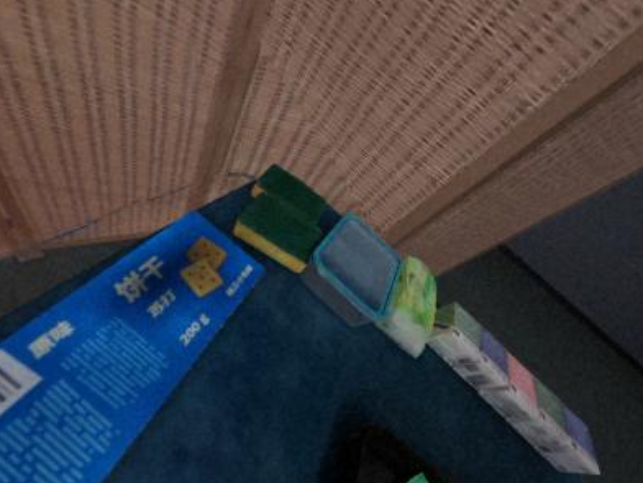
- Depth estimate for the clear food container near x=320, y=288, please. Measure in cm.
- 31.2cm
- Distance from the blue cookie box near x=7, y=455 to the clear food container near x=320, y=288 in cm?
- 26.5cm
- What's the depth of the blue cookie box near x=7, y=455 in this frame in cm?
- 9.7cm
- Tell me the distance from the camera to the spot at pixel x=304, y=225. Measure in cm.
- 34.7cm
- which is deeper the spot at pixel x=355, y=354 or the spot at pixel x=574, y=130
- The spot at pixel x=574, y=130
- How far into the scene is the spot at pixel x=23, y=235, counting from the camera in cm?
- 61.6cm
